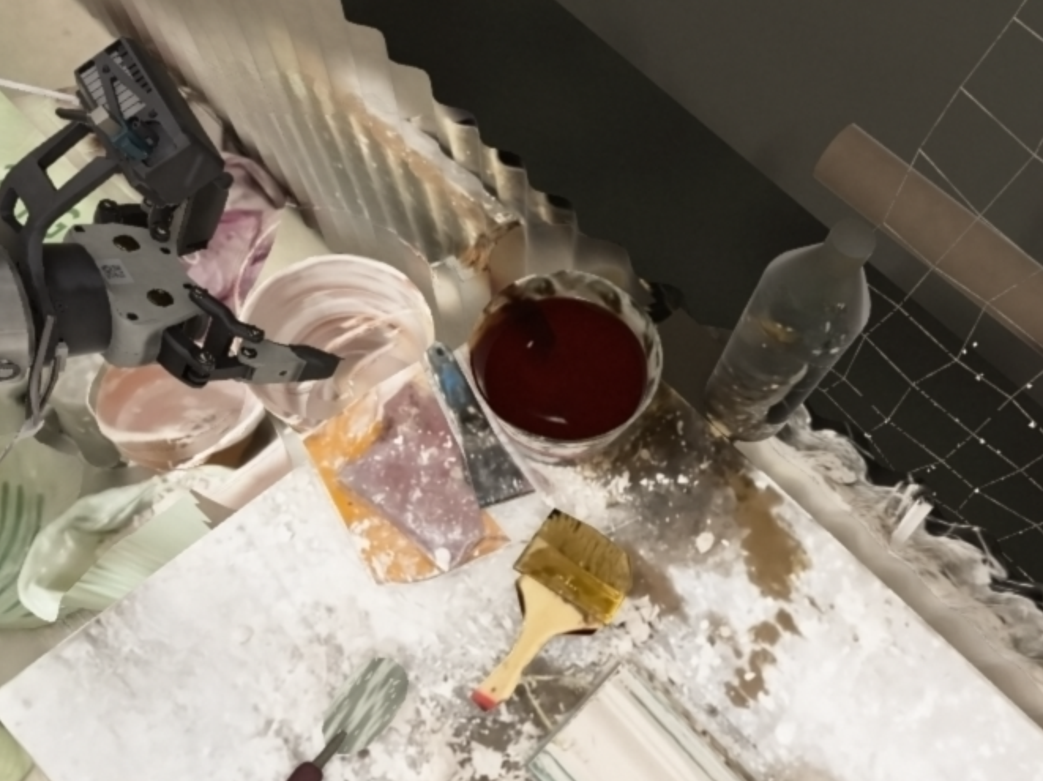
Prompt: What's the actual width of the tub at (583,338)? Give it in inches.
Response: 6.7 inches, roughly.

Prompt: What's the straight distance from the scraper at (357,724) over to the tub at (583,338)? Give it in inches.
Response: Close to 15.9 inches.

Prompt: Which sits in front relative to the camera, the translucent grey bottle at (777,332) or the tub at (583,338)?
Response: That would be the translucent grey bottle.

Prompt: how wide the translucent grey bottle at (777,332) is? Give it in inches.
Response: Somewhere near 3.4 inches.

